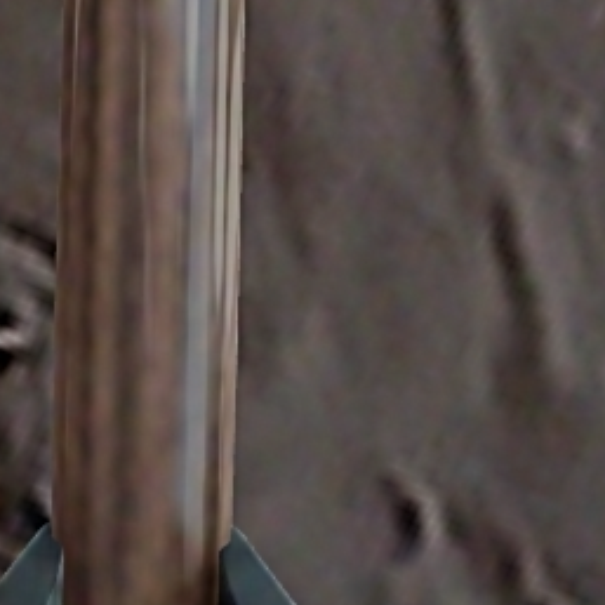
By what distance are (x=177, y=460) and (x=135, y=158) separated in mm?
33

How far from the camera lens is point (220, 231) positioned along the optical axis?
0.091 m

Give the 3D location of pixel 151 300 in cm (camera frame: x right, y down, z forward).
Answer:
(-1.7, 0.0, 8.7)

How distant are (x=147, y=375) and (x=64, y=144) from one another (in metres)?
0.028

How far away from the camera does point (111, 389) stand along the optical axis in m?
0.088

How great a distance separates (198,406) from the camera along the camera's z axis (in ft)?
0.300

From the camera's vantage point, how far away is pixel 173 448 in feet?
0.296

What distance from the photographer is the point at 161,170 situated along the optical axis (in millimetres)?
86

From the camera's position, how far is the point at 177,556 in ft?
0.302

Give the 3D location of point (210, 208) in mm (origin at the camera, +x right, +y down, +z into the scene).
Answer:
(-11, -10, 90)

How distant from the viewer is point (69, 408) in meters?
0.091

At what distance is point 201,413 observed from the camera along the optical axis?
0.301 ft

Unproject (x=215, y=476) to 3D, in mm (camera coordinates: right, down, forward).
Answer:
(-10, 20, 95)

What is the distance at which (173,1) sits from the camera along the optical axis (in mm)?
84
